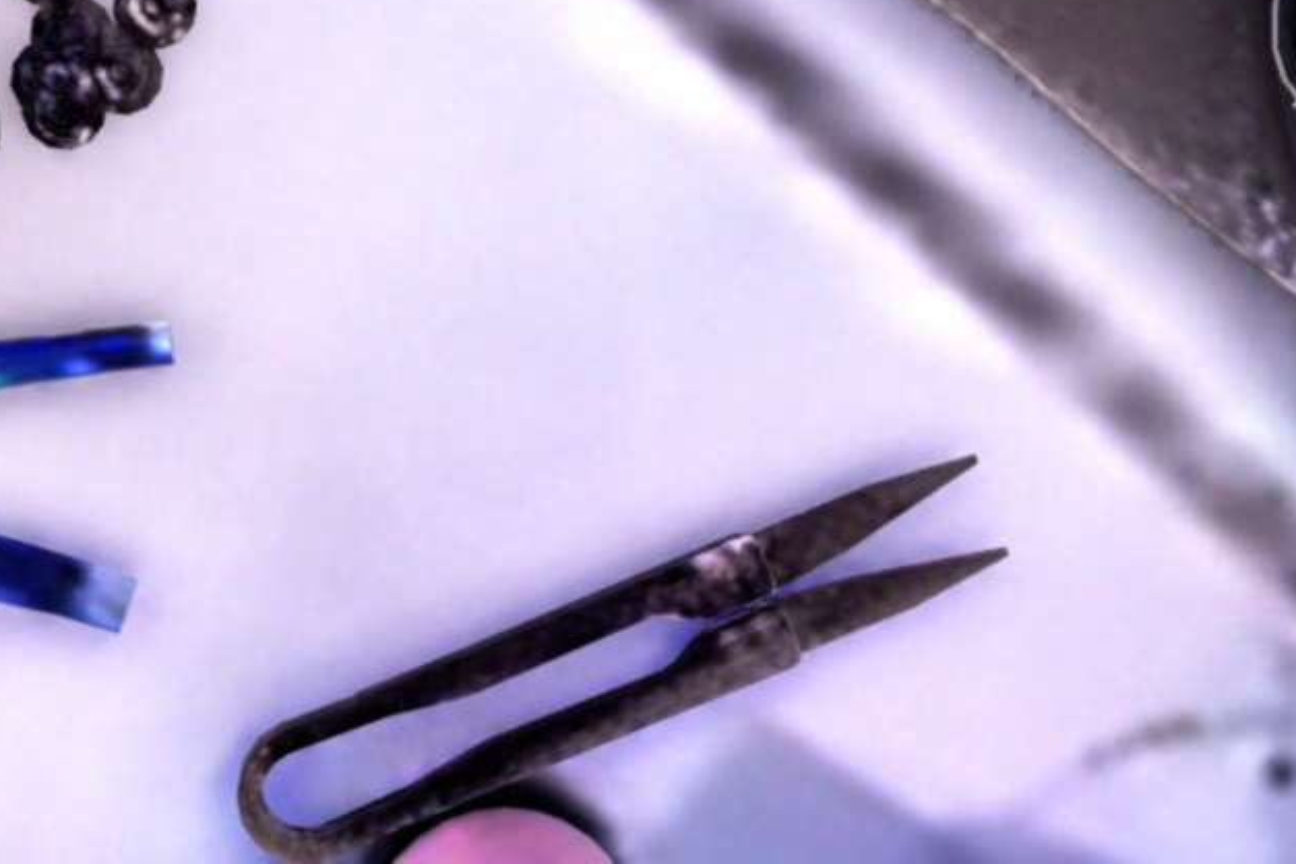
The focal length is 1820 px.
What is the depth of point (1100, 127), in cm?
24.9
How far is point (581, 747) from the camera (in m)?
0.236
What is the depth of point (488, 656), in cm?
23.4
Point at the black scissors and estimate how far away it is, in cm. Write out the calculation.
Location: (641, 596)
Opposite edges: (589, 593), (645, 727)
Span in pixels = √((645 - 589)² + (727 - 593)²) = 145 px
True span ≈ 1.9 cm
Depth = focal length × true span / span in pixels = 1820 × 1.9 / 145 = 23.8 cm
